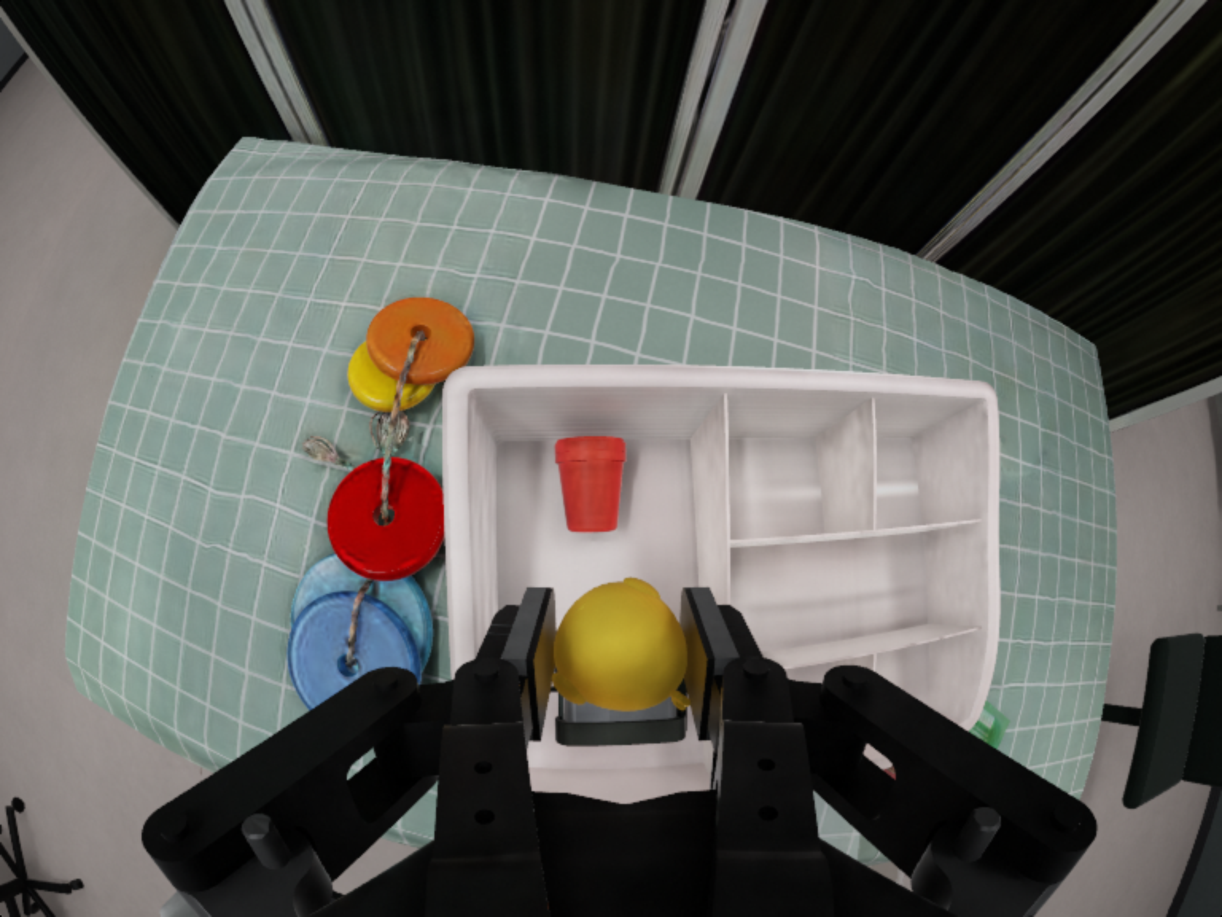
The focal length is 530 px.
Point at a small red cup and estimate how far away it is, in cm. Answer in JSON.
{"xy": [586, 476], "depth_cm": 18.5}
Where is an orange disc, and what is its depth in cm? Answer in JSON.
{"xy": [390, 357], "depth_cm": 36.4}
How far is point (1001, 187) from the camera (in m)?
0.55
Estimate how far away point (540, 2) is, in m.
0.43
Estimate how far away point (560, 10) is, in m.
0.45
